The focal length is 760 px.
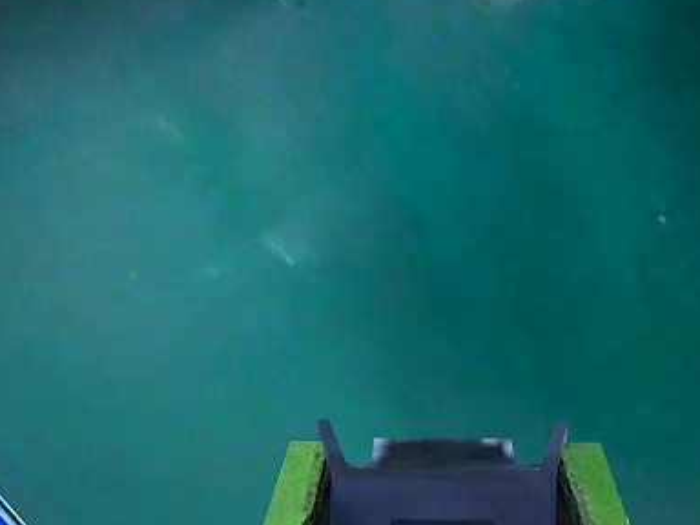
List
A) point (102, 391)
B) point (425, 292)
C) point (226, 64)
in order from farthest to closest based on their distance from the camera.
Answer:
1. point (102, 391)
2. point (425, 292)
3. point (226, 64)

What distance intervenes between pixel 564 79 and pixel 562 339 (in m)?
0.115

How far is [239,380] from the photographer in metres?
0.359

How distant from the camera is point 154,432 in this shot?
1.221 feet

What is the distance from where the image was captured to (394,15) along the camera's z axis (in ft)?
0.994

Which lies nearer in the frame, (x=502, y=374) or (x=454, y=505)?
(x=454, y=505)

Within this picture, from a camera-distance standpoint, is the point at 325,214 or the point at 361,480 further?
the point at 325,214

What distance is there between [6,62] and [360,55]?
0.142m

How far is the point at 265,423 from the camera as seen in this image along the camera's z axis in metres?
0.365

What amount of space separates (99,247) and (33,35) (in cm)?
8.8

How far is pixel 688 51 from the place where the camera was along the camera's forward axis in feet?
0.968

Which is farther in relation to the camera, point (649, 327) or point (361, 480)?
point (649, 327)

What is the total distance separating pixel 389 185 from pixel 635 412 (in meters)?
0.159

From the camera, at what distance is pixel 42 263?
1.149 feet

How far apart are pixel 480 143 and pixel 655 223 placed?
3.31 inches

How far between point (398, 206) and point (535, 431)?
0.127 m

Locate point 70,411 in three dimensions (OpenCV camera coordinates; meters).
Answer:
(-0.131, 0.071, 0.373)

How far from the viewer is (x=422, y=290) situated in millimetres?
337

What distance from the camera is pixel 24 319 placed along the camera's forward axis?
0.360 meters

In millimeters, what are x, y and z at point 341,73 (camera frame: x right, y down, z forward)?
(-3, -76, 312)

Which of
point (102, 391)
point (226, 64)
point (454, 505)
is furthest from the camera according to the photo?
point (102, 391)

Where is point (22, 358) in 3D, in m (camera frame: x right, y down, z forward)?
(-0.149, 0.045, 0.366)

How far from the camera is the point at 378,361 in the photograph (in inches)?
13.77
